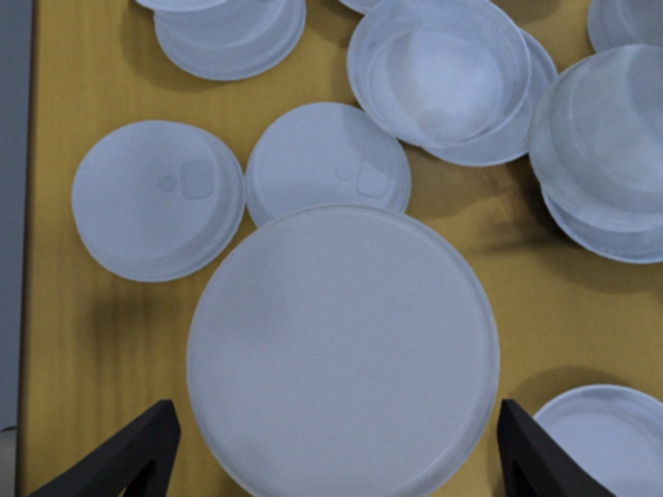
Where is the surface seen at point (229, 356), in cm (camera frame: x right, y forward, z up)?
(-2.4, 11.5, -2.6)

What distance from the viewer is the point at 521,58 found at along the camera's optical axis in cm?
21.6

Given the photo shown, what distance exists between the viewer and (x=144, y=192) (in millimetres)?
231

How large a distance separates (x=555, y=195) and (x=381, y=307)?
135mm

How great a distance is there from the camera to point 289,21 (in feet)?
0.848

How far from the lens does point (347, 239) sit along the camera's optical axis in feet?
0.393

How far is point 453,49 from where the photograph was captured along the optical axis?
0.766ft

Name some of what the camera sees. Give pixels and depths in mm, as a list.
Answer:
- white lid (177, 189): 230 mm

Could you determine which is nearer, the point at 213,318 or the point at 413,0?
the point at 213,318

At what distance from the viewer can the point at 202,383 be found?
0.113 meters

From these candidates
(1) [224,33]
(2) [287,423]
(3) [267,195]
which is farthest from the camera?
(1) [224,33]

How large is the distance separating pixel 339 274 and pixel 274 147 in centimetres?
13.0

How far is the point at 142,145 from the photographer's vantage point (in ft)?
0.779

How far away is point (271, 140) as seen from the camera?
0.233 m

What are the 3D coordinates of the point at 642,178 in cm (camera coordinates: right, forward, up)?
(12.5, 18.1, 2.8)

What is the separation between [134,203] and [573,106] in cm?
20.0

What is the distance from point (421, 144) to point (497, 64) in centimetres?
6.9

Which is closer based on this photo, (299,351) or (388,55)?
(299,351)
